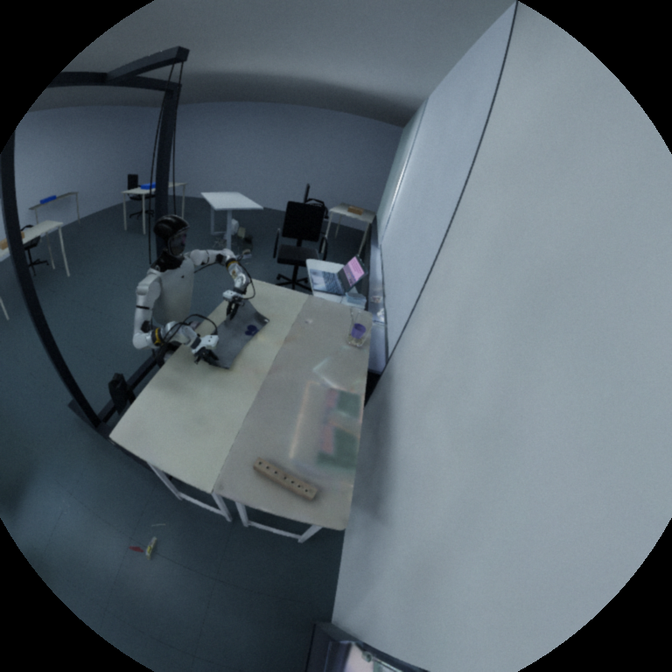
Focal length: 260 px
* **camera range to the clear container at x=353, y=338:** 122.4 cm
* **the wooden block at x=272, y=475 depth from viewpoint:** 64.9 cm
* **the laptop at x=354, y=273 depth estimate:** 196.3 cm
* **straight-line distance the laptop at x=354, y=273 to the wooden block at x=272, y=475:** 160.5 cm
* **camera depth of the point at x=464, y=433:** 56.3 cm
* **distance camera to the point at x=536, y=533:** 23.8 cm
